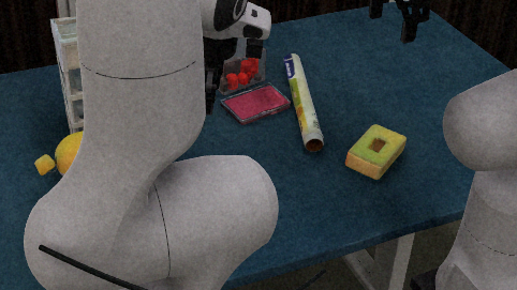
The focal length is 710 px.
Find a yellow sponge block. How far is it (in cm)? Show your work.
Location: (379, 159)
Edges: (359, 138), (391, 165)
Apparent span = sqrt((391 - 359)**2 + (165 - 138)**2) = 42 px
Actual span ~ 7.6 cm
Depth = focal length * actual span / apparent span = 710 * 7.6 / 42 = 128.5 cm
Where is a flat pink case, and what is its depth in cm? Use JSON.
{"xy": [268, 95], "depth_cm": 148.2}
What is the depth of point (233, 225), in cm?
68.2
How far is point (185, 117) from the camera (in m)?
0.614
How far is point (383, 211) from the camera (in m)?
1.215
